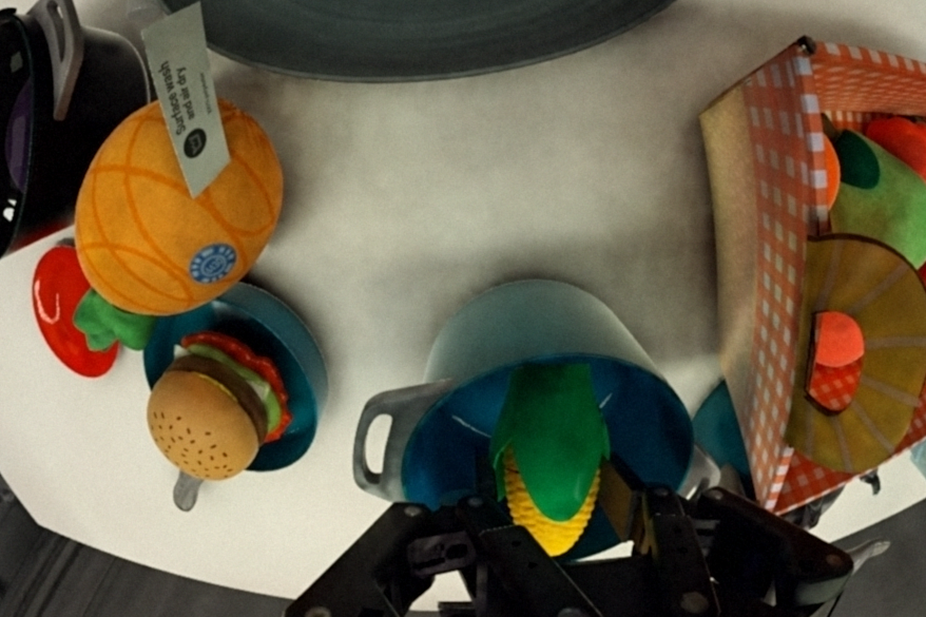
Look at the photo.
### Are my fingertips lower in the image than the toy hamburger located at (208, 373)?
yes

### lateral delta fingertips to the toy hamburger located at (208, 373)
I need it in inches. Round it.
left: 6

